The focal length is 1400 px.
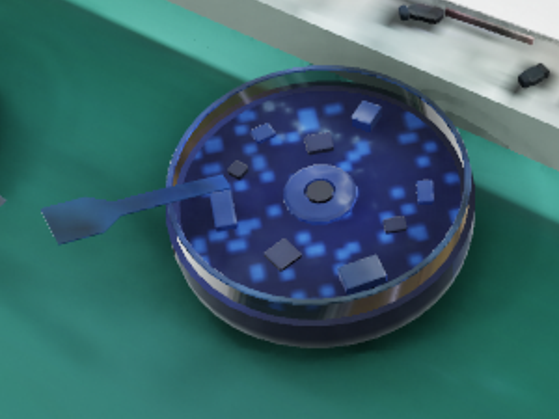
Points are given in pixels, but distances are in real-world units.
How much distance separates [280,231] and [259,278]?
0.49 inches

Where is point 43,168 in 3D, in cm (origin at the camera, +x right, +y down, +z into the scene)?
(-5.4, -0.9, 32.9)

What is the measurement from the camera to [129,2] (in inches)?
14.20

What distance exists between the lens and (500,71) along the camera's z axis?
12.37 inches

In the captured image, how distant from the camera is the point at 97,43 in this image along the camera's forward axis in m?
0.353

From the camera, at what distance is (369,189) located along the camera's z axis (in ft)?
0.977

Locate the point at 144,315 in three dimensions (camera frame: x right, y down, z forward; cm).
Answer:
(-2.9, 2.3, 30.2)

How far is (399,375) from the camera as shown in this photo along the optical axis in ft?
0.941

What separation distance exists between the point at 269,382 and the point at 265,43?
0.097 m

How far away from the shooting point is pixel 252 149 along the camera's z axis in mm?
307

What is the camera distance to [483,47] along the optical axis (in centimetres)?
31.9

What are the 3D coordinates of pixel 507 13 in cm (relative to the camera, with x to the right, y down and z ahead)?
(5.3, -4.5, 32.2)

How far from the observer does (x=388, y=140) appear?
306 millimetres

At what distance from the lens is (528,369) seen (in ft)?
0.934
